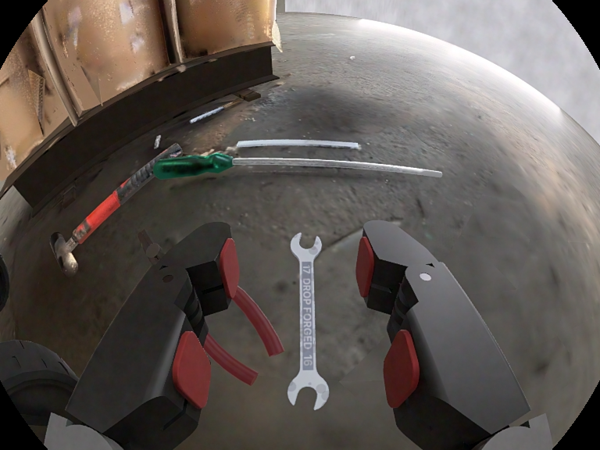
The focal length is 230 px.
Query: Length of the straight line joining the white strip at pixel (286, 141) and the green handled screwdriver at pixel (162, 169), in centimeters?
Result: Approximately 20.1 cm
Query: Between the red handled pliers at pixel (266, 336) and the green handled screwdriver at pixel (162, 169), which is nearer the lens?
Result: The red handled pliers
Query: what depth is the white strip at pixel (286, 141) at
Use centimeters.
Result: Approximately 36.6 cm
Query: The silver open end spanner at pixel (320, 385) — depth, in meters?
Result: Approximately 0.167 m
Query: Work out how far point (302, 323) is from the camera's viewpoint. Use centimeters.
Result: Approximately 20.1 cm
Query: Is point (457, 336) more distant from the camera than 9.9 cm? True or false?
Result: False
